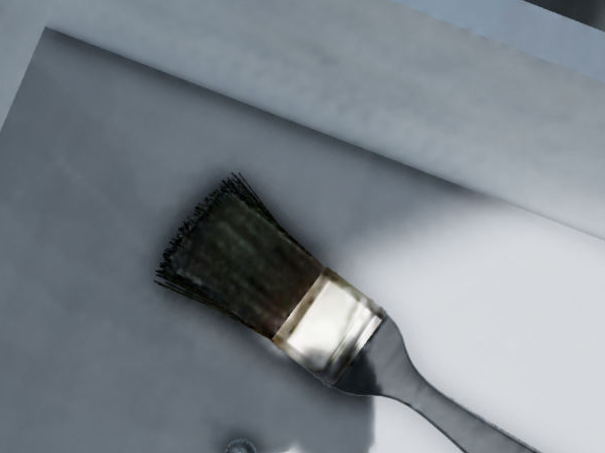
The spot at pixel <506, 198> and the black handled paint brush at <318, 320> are 8.1 cm apart.
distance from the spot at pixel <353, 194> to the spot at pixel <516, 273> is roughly 6.6 cm
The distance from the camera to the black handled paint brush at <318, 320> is 27.3 cm.
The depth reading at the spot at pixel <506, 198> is 28.3 cm.
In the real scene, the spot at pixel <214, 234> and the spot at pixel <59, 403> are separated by 8.1 cm, point to point.
